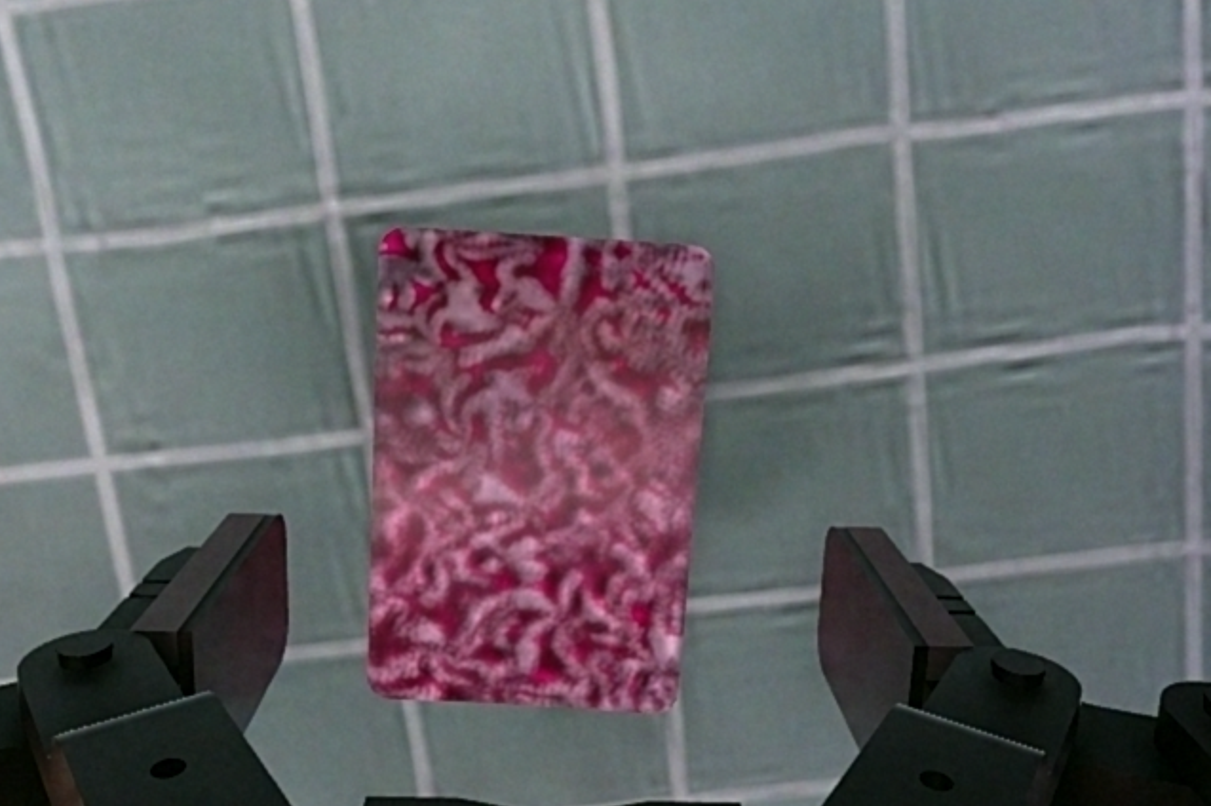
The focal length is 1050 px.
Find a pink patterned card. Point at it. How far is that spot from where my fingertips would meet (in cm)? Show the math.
Where the fingertips would meet: at (556, 575), depth ≈ 15.3 cm
Pink patterned card: at (578, 443), depth ≈ 18.3 cm
Forward = object depth - fingertip depth = 18.3 - 15.3 = 3.0 cm
Right of the fingertips ≈ 0.3 cm
Down from the fingertips ≈ -1.6 cm
Straight-line distance = sqrt(forward^2 + right^2 + down^2) = sqrt(3.0^2 + 0.3^2 + (-1.6)^2) = 3.4 cm
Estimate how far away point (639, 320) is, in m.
0.18
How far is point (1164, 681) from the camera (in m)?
0.19
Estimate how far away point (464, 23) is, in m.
0.17
